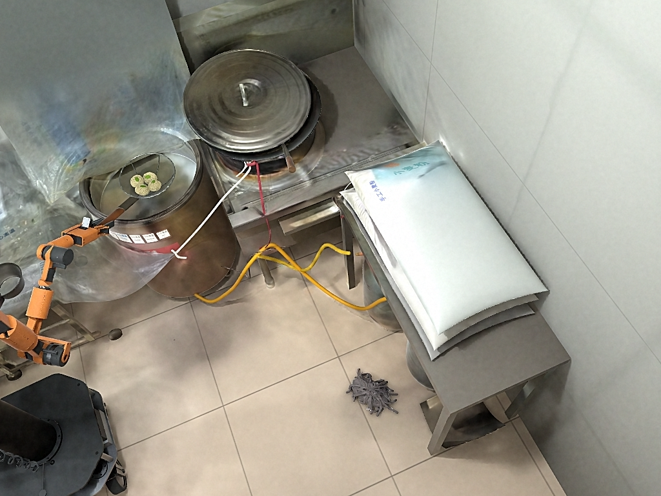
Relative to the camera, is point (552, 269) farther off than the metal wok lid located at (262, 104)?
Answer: no
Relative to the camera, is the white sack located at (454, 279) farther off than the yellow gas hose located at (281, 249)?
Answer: no
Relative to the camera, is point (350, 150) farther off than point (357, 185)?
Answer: yes
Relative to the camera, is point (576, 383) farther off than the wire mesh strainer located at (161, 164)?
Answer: no
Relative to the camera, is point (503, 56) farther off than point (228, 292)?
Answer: no
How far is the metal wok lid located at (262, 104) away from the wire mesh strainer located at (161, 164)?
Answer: about 0.5 metres
